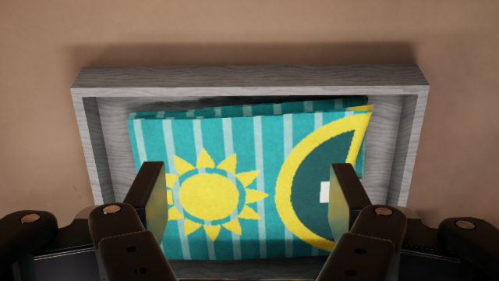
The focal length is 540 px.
Q1. For the next grasp on point <260, 210>, shift left or shift right?
A1. right

Q2. For the next grasp on point <129, 142>, shift left or shift right?
A2. left

Q3. For the next grasp on point <42, 25>, shift left or shift right?
A3. left

Q4. Please report the distance between the lens and point <260, 210>. Roughly is fine.
A4. Depth: 20 in.

